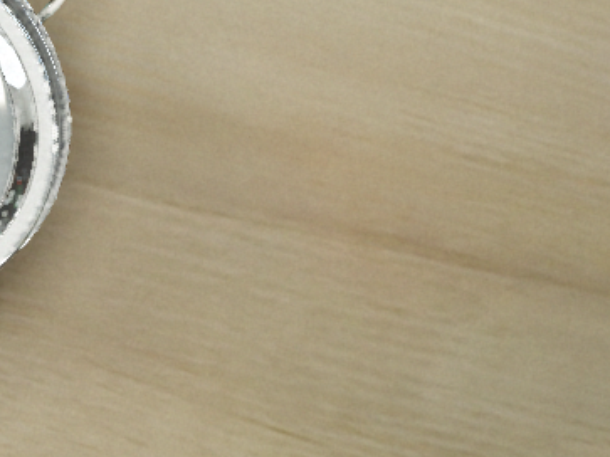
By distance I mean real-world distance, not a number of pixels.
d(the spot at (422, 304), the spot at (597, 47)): 3.5 inches
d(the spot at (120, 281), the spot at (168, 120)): 1.8 inches
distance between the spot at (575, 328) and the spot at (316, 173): 2.9 inches
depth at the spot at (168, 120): 41.2 inches
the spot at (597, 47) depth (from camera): 42.9 inches
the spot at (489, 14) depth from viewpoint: 42.7 inches
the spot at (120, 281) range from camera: 40.4 inches
